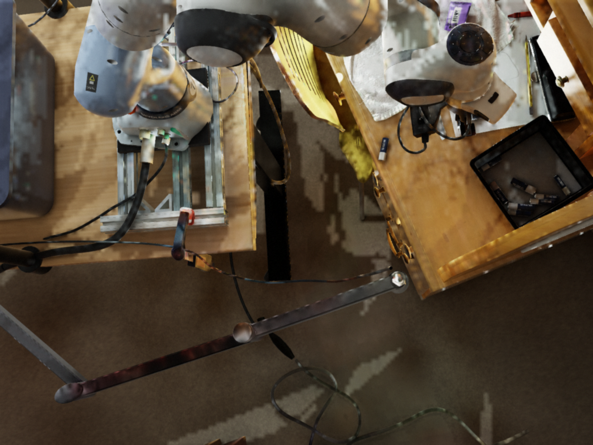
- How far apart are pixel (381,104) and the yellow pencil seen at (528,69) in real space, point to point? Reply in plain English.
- Just about 31 centimetres.
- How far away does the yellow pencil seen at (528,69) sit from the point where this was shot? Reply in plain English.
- Approximately 130 centimetres.
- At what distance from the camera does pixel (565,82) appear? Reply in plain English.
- It's roughly 111 centimetres from the lens.
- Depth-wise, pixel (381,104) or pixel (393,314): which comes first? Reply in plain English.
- That's pixel (381,104).
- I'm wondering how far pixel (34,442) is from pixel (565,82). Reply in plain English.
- Best guess: 196 centimetres.
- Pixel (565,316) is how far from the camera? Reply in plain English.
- 195 centimetres or so.
